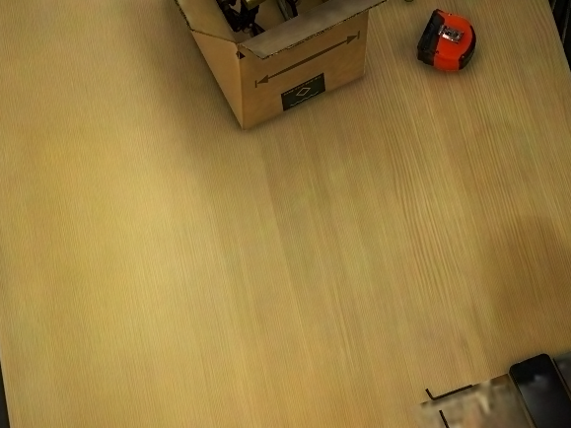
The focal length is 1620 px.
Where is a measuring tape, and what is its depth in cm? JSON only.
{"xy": [452, 51], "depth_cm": 239.0}
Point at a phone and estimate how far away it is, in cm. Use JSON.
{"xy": [551, 408], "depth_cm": 220.7}
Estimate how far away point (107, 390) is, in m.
2.25
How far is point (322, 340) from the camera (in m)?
2.27
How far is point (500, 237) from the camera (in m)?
2.32
